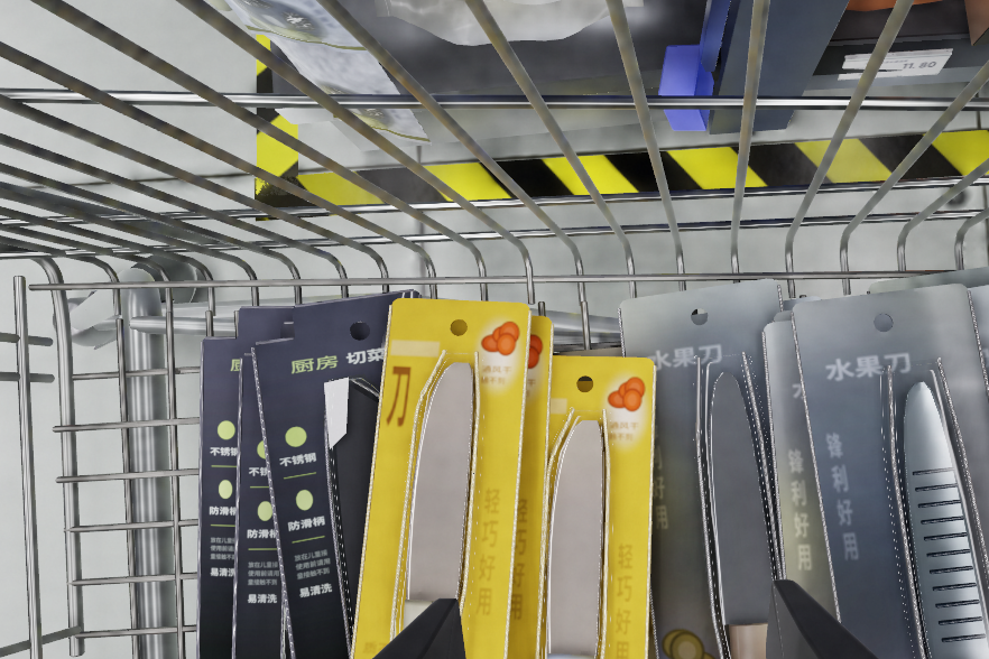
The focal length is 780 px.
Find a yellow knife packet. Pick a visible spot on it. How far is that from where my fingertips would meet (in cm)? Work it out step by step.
Where the fingertips would meet: pixel (614, 623), depth ≈ 11.2 cm
Yellow knife packet: pixel (607, 430), depth ≈ 35.0 cm
Forward = object depth - fingertip depth = 35.0 - 11.2 = 23.8 cm
Right of the fingertips ≈ -0.2 cm
Down from the fingertips ≈ -0.7 cm
Total distance = sqrt(forward^2 + right^2 + down^2) = sqrt(23.8^2 + (-0.2)^2 + (-0.7)^2) = 23.8 cm
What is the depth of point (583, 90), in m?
0.725
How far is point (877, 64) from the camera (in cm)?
19.1
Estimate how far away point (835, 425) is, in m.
0.319
